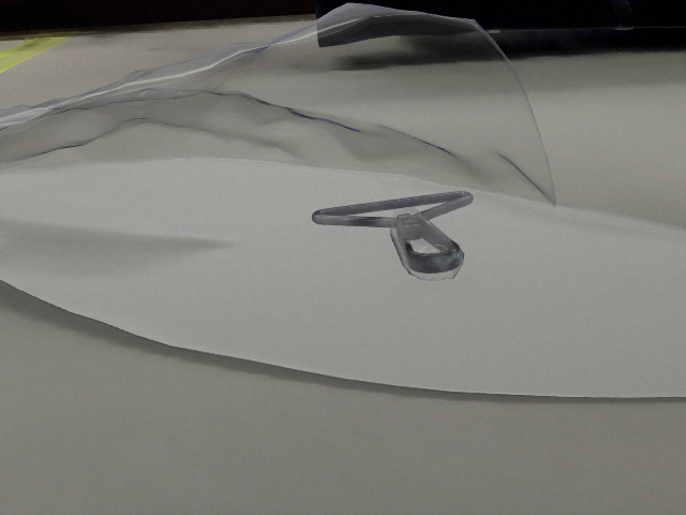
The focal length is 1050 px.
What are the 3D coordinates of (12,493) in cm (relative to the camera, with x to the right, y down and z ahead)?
(-5.3, 3.8, 16.8)

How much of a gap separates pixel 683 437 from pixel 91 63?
724mm

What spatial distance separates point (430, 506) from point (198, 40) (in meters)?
0.88

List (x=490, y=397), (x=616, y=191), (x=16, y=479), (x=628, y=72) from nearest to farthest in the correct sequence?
(x=16, y=479) → (x=490, y=397) → (x=616, y=191) → (x=628, y=72)

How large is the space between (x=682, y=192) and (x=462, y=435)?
0.18 m

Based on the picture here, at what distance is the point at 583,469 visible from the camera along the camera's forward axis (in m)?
0.17

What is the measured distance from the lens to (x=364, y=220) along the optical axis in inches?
11.75

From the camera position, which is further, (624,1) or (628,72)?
(624,1)

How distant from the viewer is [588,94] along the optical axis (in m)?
0.54

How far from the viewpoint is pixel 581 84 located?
1.909 feet

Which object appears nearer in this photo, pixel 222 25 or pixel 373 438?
pixel 373 438

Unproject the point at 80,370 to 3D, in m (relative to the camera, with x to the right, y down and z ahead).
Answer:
(-0.054, 0.023, 0.216)

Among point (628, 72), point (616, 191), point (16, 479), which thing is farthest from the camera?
point (628, 72)

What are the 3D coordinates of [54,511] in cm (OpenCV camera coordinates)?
(-4.4, 3.9, 16.2)

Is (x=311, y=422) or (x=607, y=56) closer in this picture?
(x=311, y=422)

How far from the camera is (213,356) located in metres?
0.22

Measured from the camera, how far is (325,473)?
169 millimetres

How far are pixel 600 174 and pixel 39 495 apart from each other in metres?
0.25

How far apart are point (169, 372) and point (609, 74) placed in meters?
0.46

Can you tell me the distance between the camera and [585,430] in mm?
179

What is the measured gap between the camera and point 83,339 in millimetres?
234

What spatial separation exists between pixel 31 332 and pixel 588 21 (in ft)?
1.81

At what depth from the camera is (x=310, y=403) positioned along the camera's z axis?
0.640ft
